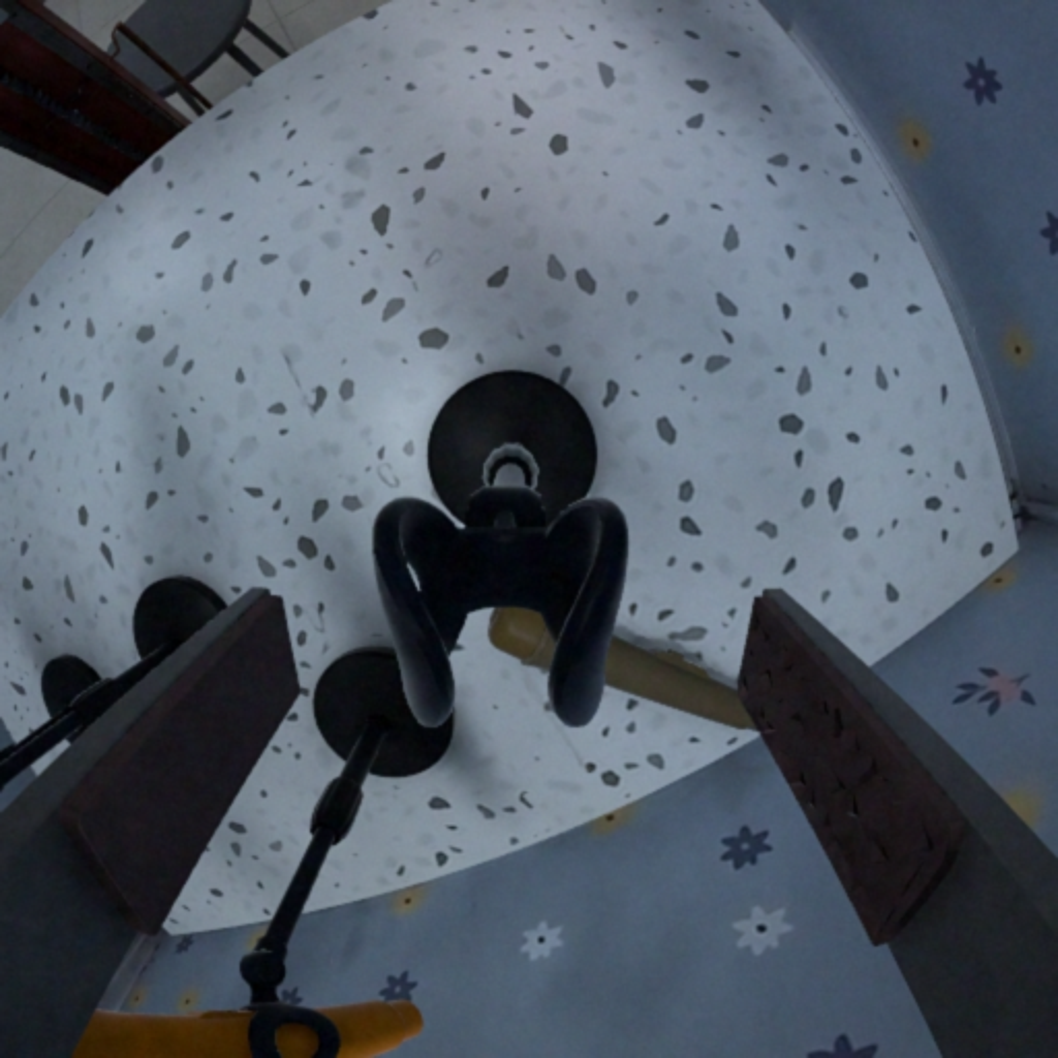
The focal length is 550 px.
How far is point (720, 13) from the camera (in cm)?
30.2
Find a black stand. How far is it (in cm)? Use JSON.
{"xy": [507, 459], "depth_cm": 22.3}
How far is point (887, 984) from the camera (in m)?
0.170
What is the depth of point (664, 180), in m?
0.335
